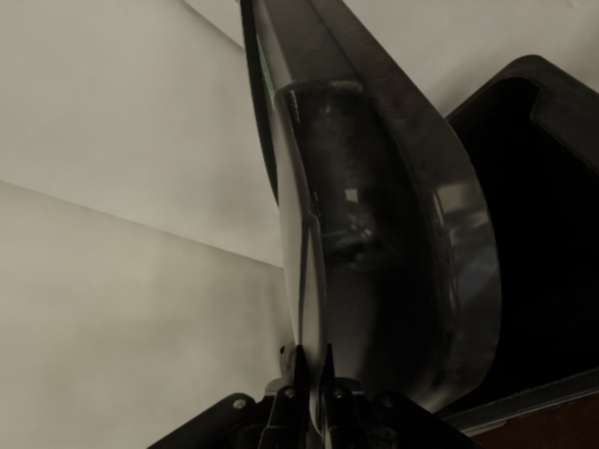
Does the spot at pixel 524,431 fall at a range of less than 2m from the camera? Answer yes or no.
Yes
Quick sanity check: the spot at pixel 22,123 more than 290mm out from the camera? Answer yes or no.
Yes
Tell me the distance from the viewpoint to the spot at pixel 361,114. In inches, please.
4.5in
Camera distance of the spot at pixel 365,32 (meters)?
0.138m
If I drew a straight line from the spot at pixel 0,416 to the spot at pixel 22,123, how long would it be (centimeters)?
50.1cm
